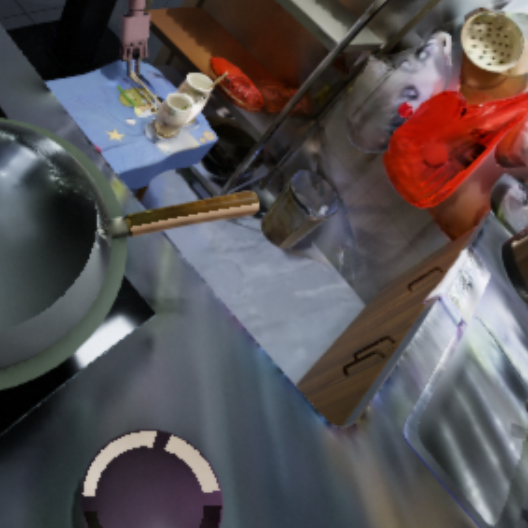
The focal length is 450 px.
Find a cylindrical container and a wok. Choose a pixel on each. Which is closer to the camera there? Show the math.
Cylindrical container: at (299, 219), depth ≈ 182.2 cm
Wok: at (84, 329), depth ≈ 42.7 cm
Compare the depths: 42.7 < 182.2
Answer: wok
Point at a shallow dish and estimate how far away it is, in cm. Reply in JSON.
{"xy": [137, 476], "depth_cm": 52.5}
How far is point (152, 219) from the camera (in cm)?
49.9
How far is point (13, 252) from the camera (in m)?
0.351
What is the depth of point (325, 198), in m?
1.941
